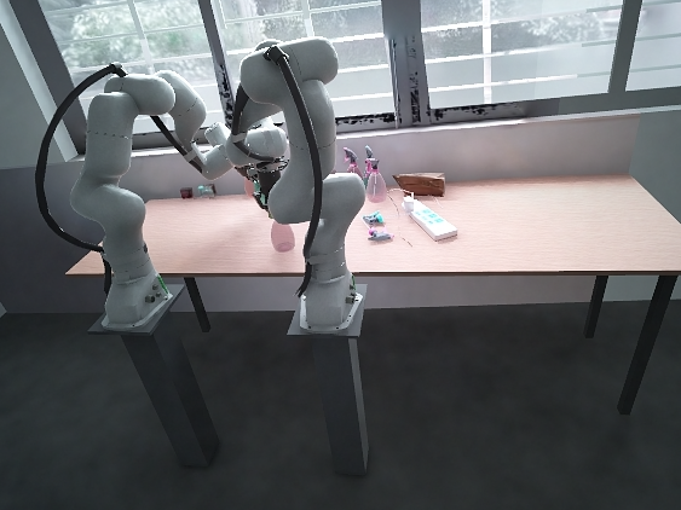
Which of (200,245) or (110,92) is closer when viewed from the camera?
(110,92)

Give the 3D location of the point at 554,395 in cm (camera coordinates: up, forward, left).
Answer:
(-58.7, 185.9, -89.4)

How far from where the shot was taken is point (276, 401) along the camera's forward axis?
2000mm

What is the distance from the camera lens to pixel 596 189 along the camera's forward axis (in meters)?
1.798

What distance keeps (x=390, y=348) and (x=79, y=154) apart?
71.57 inches

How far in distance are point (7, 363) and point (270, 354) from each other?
4.602 ft

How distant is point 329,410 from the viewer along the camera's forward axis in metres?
1.490

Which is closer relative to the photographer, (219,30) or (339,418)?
(339,418)

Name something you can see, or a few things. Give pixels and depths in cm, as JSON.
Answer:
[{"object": "white power strip", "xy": [434, 229], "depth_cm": 160.6}, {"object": "pink spray bottle", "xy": [373, 186], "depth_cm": 185.3}, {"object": "window", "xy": [410, 76], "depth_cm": 185.9}]

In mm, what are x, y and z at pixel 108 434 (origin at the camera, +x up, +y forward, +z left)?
(-762, 1953, 984)

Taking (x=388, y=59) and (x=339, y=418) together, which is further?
(x=388, y=59)

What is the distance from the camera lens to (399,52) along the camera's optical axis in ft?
5.957

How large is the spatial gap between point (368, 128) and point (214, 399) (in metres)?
1.394

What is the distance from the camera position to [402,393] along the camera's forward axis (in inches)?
77.19

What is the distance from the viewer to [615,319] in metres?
2.197

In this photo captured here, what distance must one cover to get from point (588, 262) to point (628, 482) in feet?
2.633

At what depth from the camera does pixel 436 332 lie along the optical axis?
2258 millimetres

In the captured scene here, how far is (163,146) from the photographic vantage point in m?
2.209
